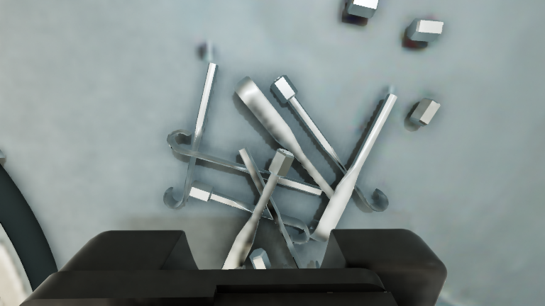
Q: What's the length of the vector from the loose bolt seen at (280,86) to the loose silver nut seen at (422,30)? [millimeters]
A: 79 mm.
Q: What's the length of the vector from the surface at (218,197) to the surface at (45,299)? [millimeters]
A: 102 mm.
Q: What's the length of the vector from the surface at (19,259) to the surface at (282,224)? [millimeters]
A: 148 mm.
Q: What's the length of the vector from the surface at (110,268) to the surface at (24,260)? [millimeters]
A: 149 mm.
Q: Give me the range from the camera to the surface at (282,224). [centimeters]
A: 13.2 cm.
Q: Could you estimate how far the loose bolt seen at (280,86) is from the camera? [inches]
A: 4.8 in.
